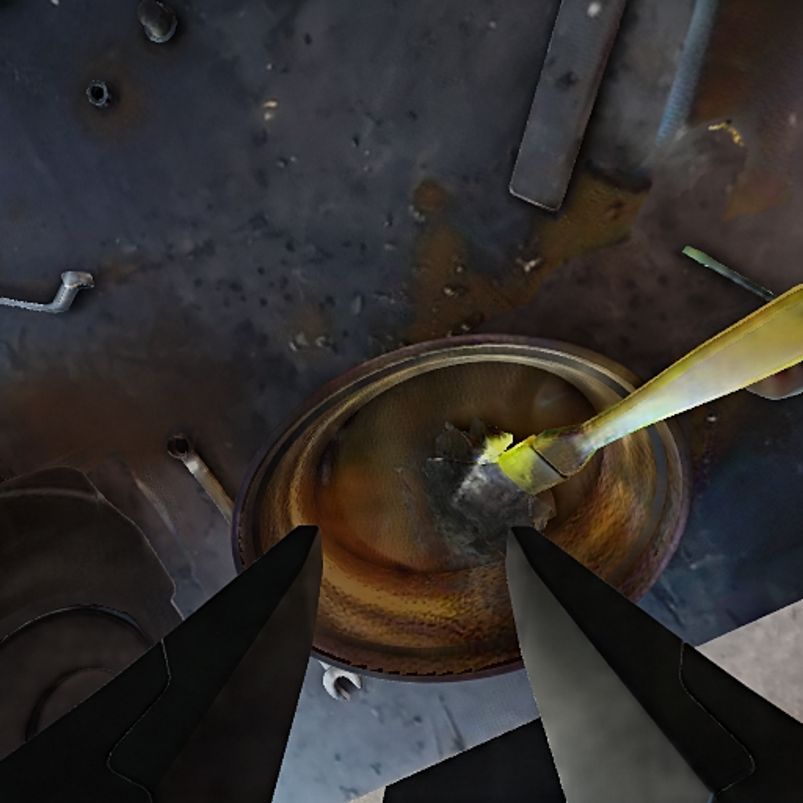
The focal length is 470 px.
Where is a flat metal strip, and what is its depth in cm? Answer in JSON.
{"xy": [570, 91], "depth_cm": 19.4}
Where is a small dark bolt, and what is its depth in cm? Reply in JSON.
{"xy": [157, 16], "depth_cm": 21.3}
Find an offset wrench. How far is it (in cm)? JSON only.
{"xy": [80, 278], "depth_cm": 23.7}
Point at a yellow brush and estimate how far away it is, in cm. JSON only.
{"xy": [472, 463], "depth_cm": 20.6}
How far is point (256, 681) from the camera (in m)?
0.057
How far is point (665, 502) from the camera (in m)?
0.158
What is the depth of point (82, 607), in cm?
17.7
